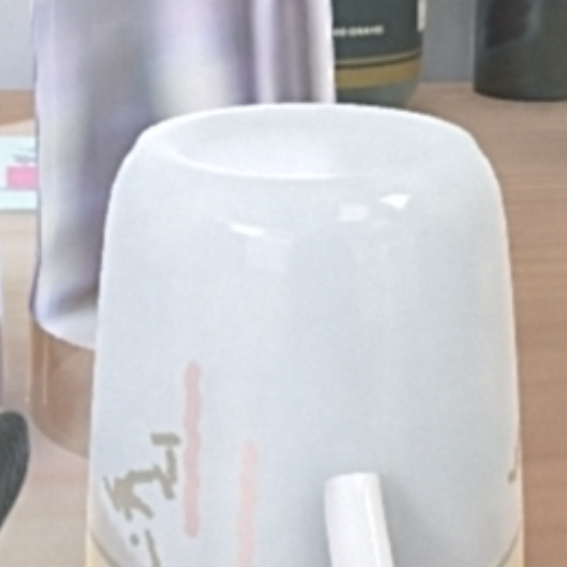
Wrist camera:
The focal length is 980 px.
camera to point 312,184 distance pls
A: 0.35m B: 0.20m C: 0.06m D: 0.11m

D

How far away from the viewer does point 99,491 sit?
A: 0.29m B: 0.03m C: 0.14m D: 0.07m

C

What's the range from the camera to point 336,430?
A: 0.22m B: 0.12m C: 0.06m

B

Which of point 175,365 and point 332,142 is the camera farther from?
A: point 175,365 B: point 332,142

B

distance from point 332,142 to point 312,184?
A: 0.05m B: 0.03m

B

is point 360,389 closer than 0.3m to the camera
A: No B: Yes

B

